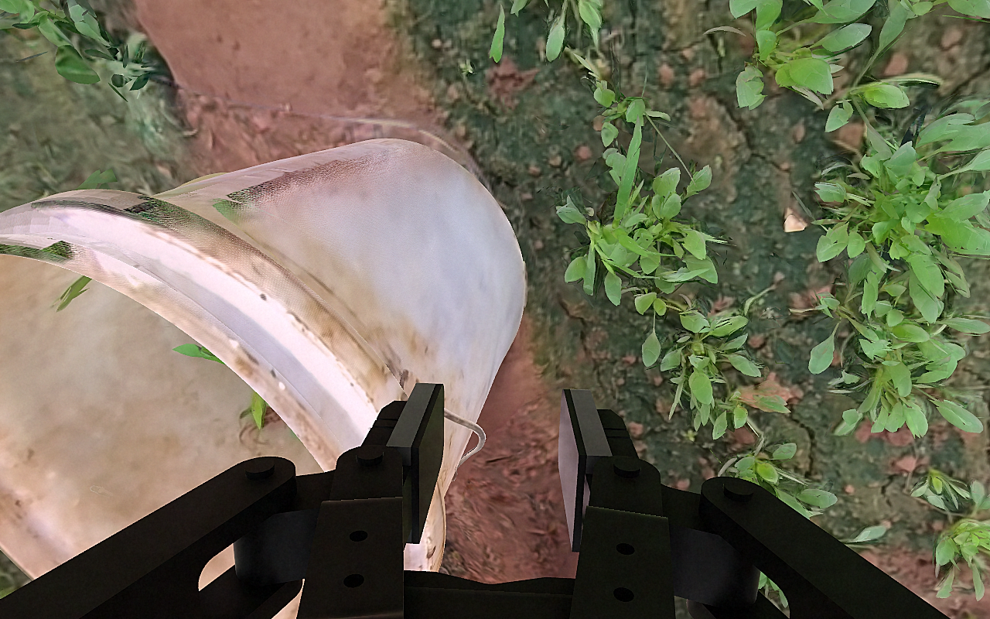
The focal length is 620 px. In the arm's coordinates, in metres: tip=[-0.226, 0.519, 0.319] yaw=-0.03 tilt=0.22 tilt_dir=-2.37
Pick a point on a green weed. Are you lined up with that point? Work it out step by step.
Green weed: pixel (603, 173)
Going straight down, the gripper lands at: (590, 156)
Error right in the image ≈ 0.011 m
Error up in the image ≈ -0.014 m
Image right, in the arm's axes = (cos(yaw), sin(yaw)) = (cos(-0.03), sin(-0.03)) = (1.000, -0.030)
Image up, in the arm's axes = (-sin(yaw), cos(yaw)) = (0.030, 1.000)
Move = error right × image right + error up × image up = 0.011 × (1.000, -0.030) + (-0.014) × (0.030, 1.000) = (0.011, -0.014) m
Target = tip + move = (-0.226, 0.519) + (0.011, -0.014) = (-0.215, 0.505) m
Distance to move = √(0.011² + (-0.014)²) = 0.018 m
Lined up (within 0.02 m)? 0.018 < 0.02, so yes
